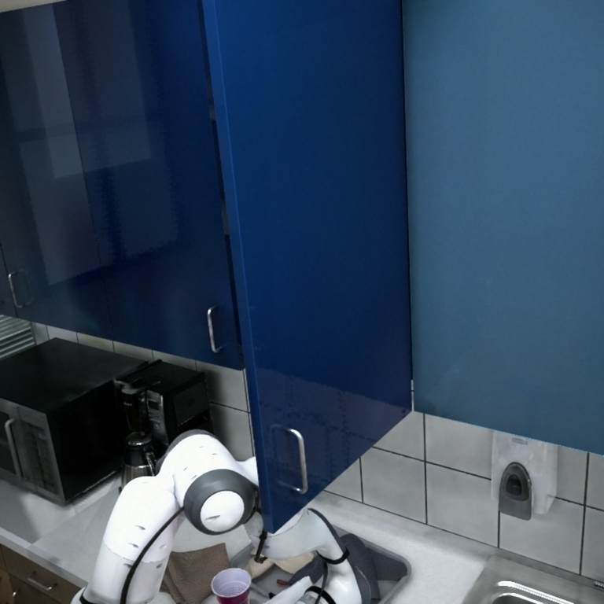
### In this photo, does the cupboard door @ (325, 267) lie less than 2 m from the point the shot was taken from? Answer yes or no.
yes

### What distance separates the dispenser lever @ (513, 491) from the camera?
roughly 1.58 m

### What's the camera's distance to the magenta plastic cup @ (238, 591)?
roughly 1.64 m

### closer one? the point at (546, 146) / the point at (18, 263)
the point at (546, 146)

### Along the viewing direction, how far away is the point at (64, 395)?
roughly 2.11 m

